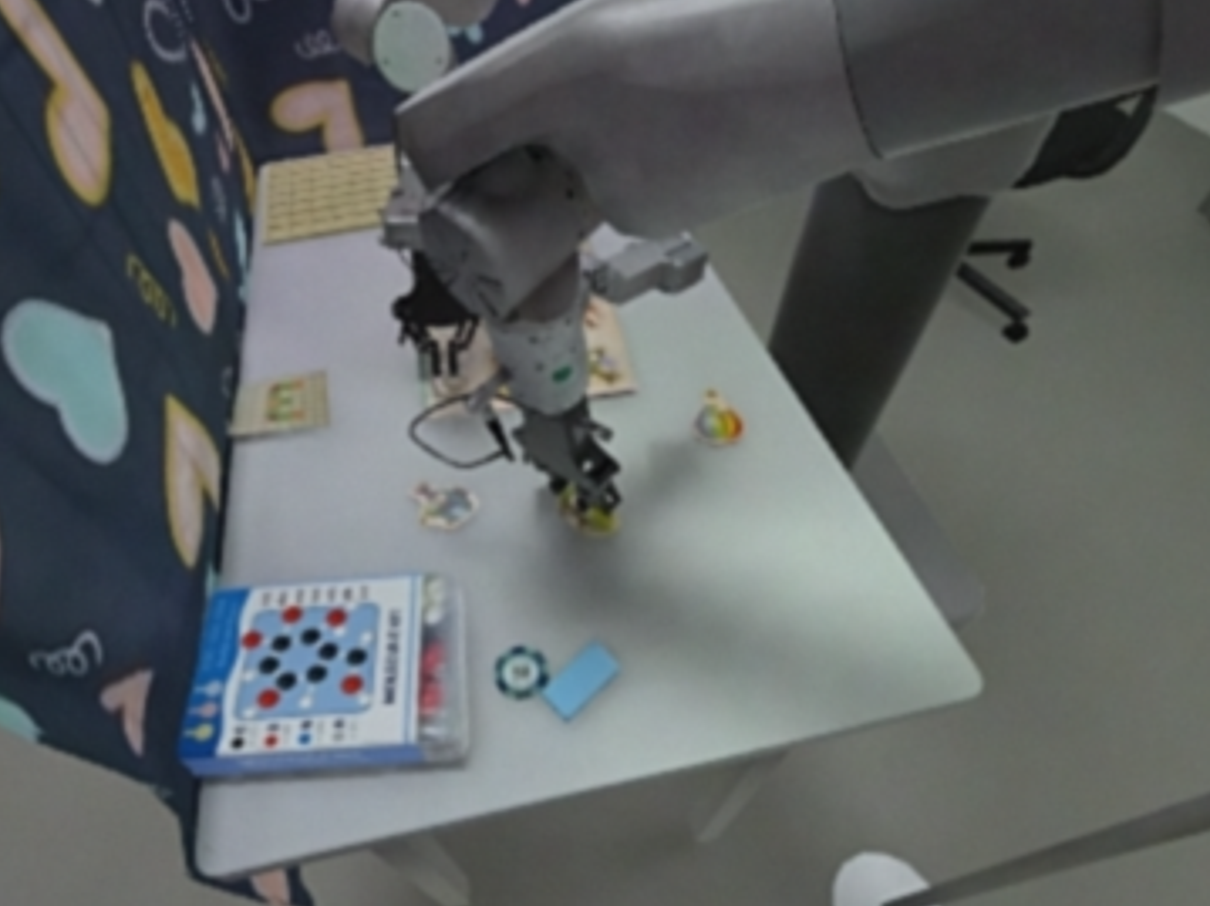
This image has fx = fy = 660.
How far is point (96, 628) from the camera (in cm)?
34.6
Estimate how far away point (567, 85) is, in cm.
23.5
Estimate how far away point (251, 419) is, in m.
0.651
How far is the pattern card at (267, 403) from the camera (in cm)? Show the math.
Actual size ≈ 9.4 cm
Edge pixels: (232, 407), (326, 398)
Apparent size = √((326 - 232)² + (407 - 398)²) = 94 px
Depth = focal length · actual size / apparent size = 660 · 9.4 / 94 = 66.0 cm
